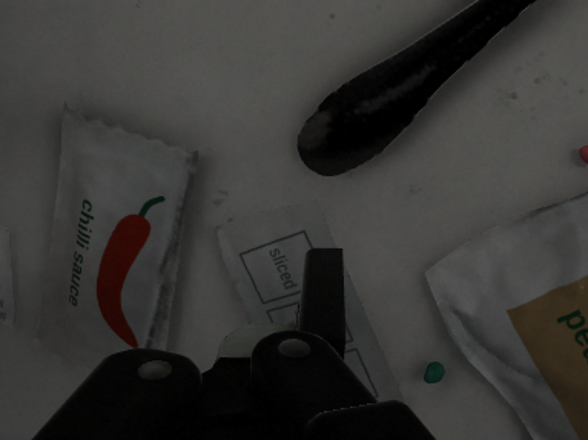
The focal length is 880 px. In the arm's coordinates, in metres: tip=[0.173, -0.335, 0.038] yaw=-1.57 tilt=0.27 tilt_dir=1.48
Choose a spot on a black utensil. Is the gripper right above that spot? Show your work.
Black utensil: pixel (379, 115)
Going straight down, the gripper lands at: (507, 183)
Gap right in the picture ≈ -0.036 m
Gap up in the picture ≈ 0.017 m
Picture right, in the arm's axes = (cos(yaw), sin(yaw)) = (cos(-1.57), sin(-1.57)) = (0.001, -1.000)
Picture up, in the arm's axes = (-sin(yaw), cos(yaw)) = (1.000, 0.001)
Move = gap right * picture right + gap up * picture up = -0.036 * (0.001, -1.000) + 0.017 * (1.000, 0.001) = (0.017, 0.036) m
New position = tip + move = (0.173, -0.335) + (0.017, 0.036) = (0.190, -0.299) m
Distance to move = sqrt(0.017^2 + 0.036^2) = 0.040 m
Lined up (within 0.02 m)? 0.040 >= 0.02, so no
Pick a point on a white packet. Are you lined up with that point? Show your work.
White packet: pixel (126, 218)
Going straight down, the gripper lands at: (507, 183)
Gap right in the picture ≈ -0.113 m
Gap up in the picture ≈ -0.021 m
Picture right, in the arm's axes = (cos(yaw), sin(yaw)) = (cos(-1.57), sin(-1.57)) = (0.001, -1.000)
Picture up, in the arm's axes = (-sin(yaw), cos(yaw)) = (1.000, 0.001)
Move = gap right * picture right + gap up * picture up = -0.113 * (0.001, -1.000) + (-0.021) * (1.000, 0.001) = (-0.021, 0.113) m
New position = tip + move = (0.173, -0.335) + (-0.021, 0.113) = (0.152, -0.222) m
Distance to move = sqrt((-0.021)^2 + 0.113^2) = 0.115 m
Lined up (within 0.02 m)? 0.115 >= 0.02, so no
